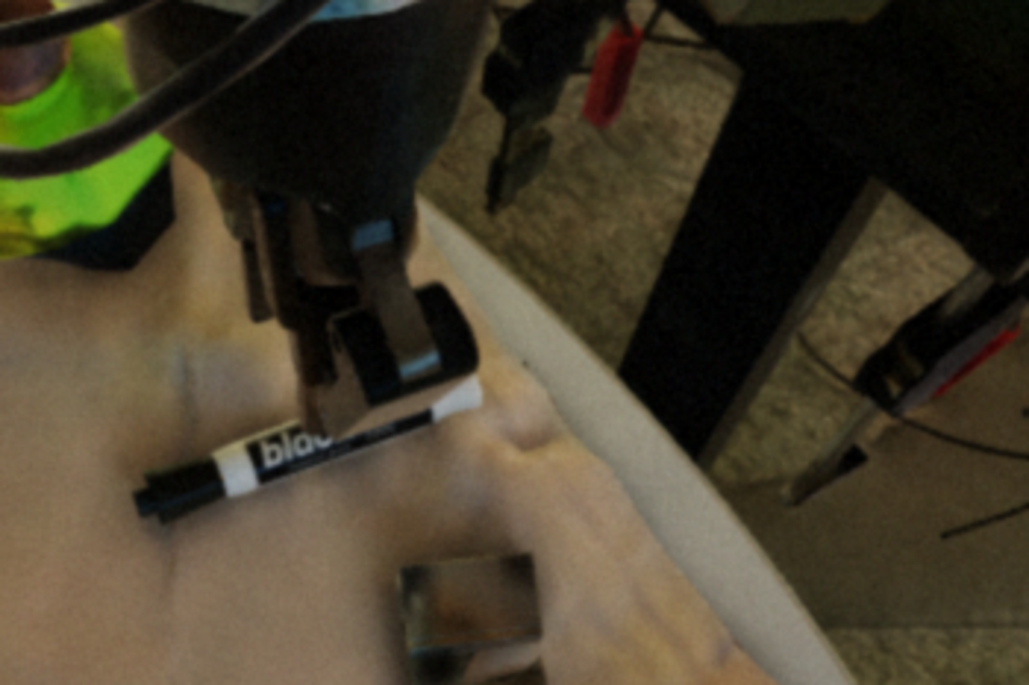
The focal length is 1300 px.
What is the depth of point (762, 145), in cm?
64.8
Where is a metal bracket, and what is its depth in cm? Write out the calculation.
Location: (477, 601)
Opposite edges: (403, 639), (543, 622)
Apparent size = sqrt((543 - 403)^2 + (639 - 622)^2) = 141 px
Real size ≈ 4.4 cm
Distance = focal length * real size / apparent size = 1300 * 4.4 / 141 = 40.6 cm
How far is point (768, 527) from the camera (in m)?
1.232
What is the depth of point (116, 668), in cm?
41.0
